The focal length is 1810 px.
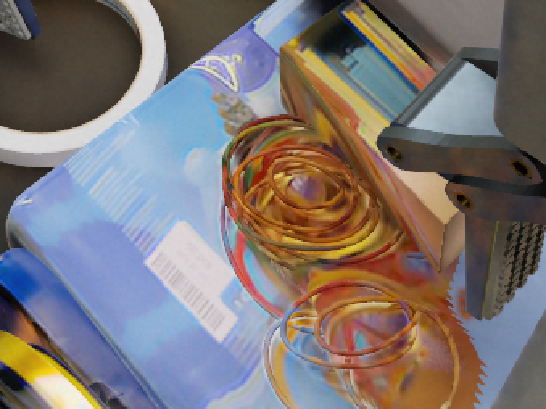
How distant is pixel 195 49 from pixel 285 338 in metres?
0.18

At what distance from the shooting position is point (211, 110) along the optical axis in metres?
0.65

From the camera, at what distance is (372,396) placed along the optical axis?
0.59 meters

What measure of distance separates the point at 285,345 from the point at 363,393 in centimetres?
3.0

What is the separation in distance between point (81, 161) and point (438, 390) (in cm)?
15.1

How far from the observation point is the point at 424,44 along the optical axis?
602 mm

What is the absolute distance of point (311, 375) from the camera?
0.60 meters

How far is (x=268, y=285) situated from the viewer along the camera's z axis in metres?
0.61

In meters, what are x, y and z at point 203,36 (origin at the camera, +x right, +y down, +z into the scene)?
(-0.029, -0.069, 0.745)

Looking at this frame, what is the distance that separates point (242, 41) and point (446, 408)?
0.16m

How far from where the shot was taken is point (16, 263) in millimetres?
586

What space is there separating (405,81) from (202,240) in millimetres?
89

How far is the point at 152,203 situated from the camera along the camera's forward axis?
0.63m

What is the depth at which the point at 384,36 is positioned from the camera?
2.041ft

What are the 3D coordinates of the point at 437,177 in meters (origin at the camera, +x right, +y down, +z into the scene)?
(0.054, -0.009, 0.593)

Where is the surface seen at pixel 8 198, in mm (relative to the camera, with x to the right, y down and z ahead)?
(-103, -2, 708)

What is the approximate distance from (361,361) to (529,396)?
35.5cm

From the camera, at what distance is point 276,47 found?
2.180ft
